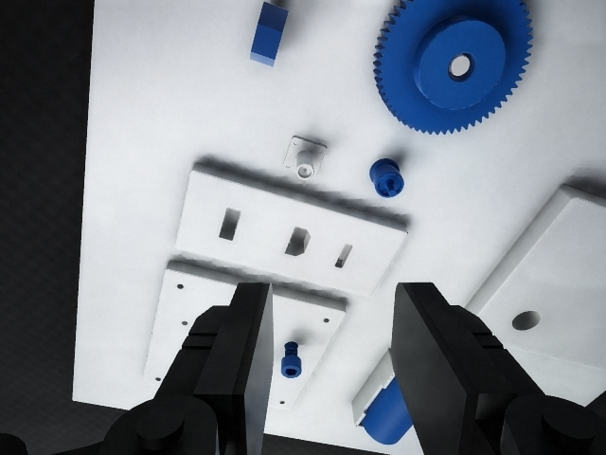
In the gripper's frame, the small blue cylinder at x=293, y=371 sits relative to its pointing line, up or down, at 11.4 cm down.
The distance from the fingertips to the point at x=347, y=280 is 15.0 cm.
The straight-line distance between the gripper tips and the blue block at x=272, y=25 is 11.4 cm.
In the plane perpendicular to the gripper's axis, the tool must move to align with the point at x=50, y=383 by 19.7 cm to the left and 15.6 cm down.
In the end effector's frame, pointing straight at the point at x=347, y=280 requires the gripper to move down.
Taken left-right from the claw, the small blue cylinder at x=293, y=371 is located 1.3 cm to the left.
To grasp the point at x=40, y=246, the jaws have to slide left.
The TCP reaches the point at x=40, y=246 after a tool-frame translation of 15.9 cm to the left, 3.4 cm down and 14.7 cm forward.
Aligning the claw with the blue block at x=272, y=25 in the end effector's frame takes 1.8 cm to the left and 7.3 cm up.
